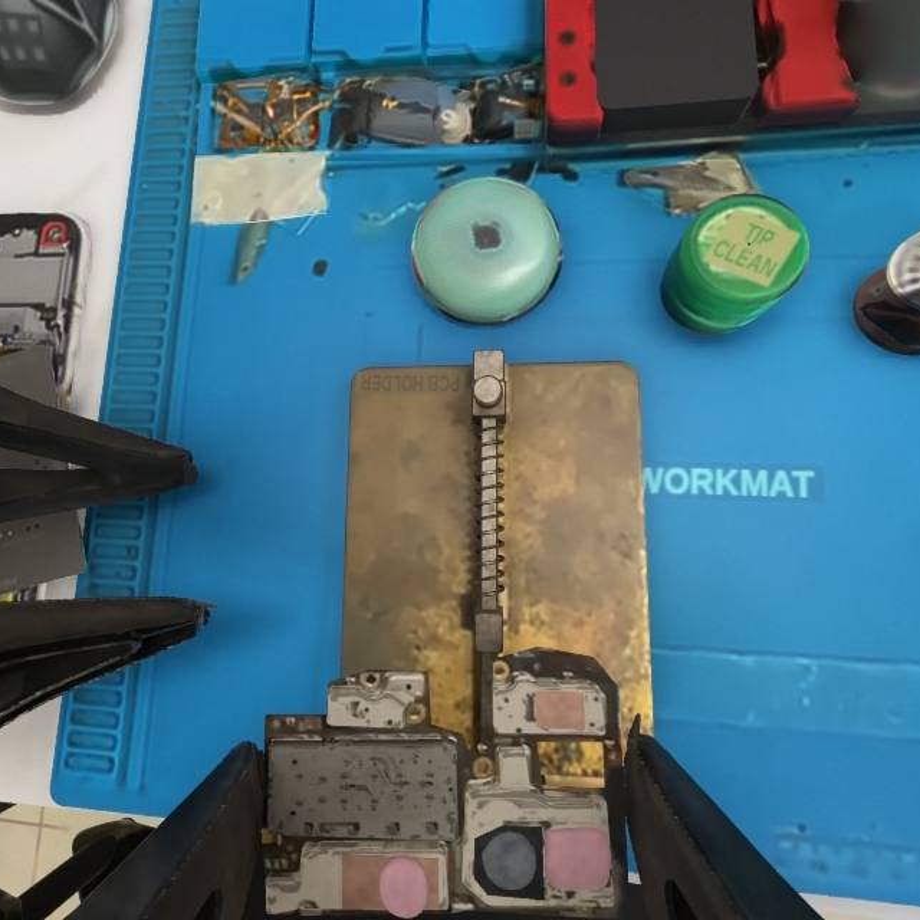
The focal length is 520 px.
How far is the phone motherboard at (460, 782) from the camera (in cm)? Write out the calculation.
Actual span ≈ 6.3 cm
Edge pixels: (263, 781), (623, 783)
Span in the image = √((623 − 263)² + (783 − 781)²) = 360 px
Distance from the camera = focal length × actual span ÷ span in the image = 520 × 6.3 ÷ 360 = 9.1 cm
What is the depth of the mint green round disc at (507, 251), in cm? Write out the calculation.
Actual span ≈ 4.5 cm
Edge pixels: (411, 251), (563, 251)
Span in the image = 563 − 411 = 152 px
Distance from the camera = focal length × actual span ÷ span in the image = 520 × 4.5 ÷ 152 = 15.4 cm
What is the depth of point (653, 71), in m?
0.141
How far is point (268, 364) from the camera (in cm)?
16.6
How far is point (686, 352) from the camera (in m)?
0.151
